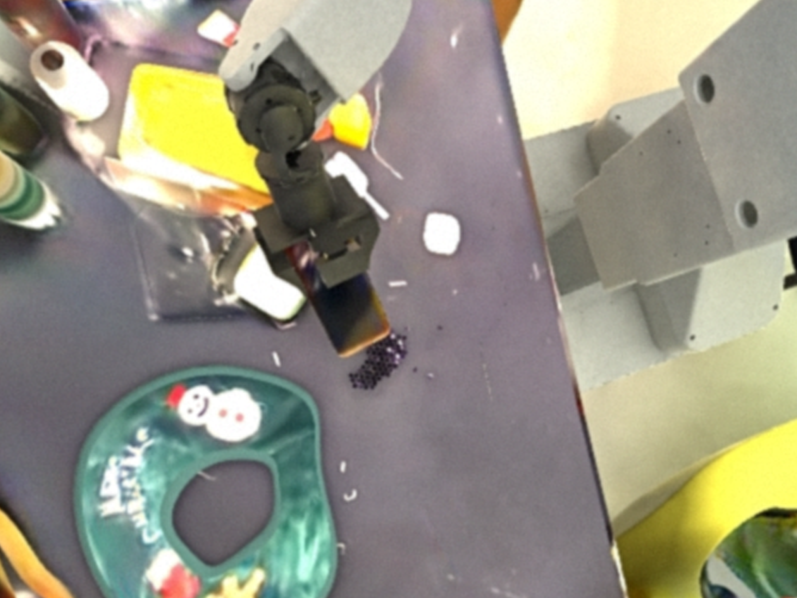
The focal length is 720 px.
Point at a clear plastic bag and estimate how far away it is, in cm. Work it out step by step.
Location: (181, 231)
Opposite edges: (175, 183), (175, 320)
Size in the image = 320 − 183 = 137 px
Actual size ≈ 15.6 cm
Depth = focal length × actual size / size in the image = 720 × 15.6 / 137 = 82.0 cm
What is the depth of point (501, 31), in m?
1.431
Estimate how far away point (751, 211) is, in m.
0.756
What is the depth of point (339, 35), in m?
0.599
